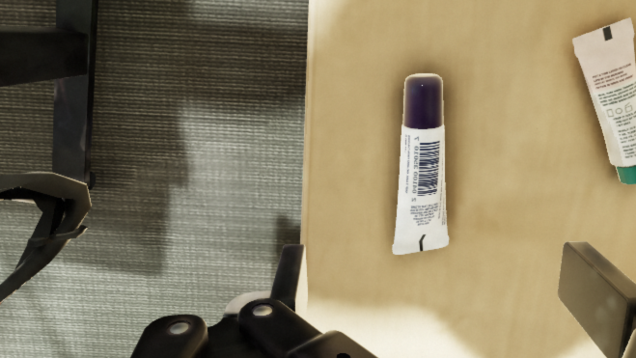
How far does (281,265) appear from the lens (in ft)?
0.45

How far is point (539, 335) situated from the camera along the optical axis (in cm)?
23.5

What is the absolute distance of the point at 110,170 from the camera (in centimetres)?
103.7

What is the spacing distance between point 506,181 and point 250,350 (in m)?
0.15

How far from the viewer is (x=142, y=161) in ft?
3.37

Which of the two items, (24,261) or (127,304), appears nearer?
(24,261)

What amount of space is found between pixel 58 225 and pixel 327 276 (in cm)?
15.7

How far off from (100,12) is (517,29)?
94.9cm

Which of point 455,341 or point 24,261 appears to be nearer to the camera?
point 24,261

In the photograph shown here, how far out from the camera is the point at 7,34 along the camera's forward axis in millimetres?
678

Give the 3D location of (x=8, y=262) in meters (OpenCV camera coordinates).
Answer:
(-0.729, 0.198, 1.120)

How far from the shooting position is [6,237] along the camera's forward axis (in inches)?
43.34

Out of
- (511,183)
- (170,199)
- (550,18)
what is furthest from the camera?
(170,199)

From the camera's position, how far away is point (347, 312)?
23.7 centimetres

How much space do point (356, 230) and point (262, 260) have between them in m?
0.89

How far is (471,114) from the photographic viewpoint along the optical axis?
0.20 m

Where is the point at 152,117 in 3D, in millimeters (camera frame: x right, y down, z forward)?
(-351, -132, 996)

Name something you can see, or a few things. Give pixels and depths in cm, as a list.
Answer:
- small white tube [601, 75]: 18.6 cm
